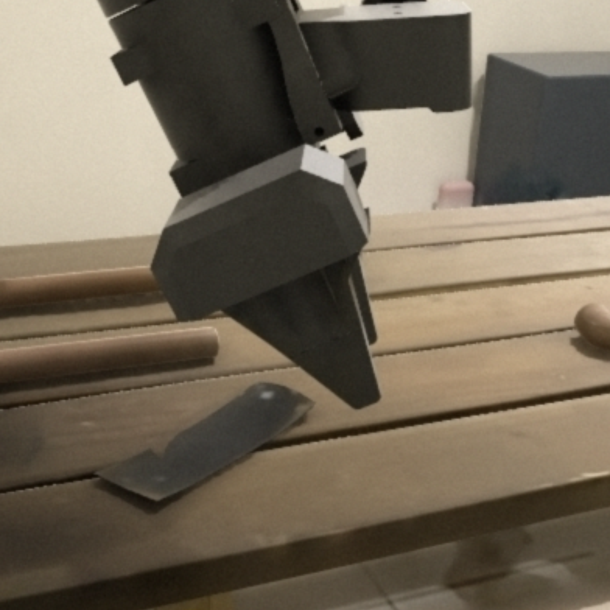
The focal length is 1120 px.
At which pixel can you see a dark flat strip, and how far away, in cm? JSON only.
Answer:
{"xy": [210, 442], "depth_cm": 65.7}

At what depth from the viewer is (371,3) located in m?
0.411

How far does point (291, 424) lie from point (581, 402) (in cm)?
20.0

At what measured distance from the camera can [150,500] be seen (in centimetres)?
60.5

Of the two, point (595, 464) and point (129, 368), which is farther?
point (129, 368)

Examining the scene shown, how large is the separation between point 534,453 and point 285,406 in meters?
0.155

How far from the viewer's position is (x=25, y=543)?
1.845 ft

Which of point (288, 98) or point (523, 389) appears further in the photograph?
point (523, 389)

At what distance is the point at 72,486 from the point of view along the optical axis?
61.5 cm

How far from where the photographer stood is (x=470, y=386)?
745 millimetres

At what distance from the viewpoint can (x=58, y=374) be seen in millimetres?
727

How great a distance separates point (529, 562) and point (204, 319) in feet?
3.507

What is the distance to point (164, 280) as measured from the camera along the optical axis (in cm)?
32.8

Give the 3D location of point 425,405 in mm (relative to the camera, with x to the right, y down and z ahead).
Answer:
(78, 65, 716)

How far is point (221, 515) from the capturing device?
23.36 inches

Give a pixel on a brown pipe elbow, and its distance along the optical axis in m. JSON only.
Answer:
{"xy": [601, 322], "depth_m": 0.799}

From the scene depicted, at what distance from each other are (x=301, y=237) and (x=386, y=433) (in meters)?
0.382

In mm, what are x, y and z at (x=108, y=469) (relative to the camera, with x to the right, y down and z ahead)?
(-109, 92, 624)

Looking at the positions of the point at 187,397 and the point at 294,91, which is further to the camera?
the point at 187,397
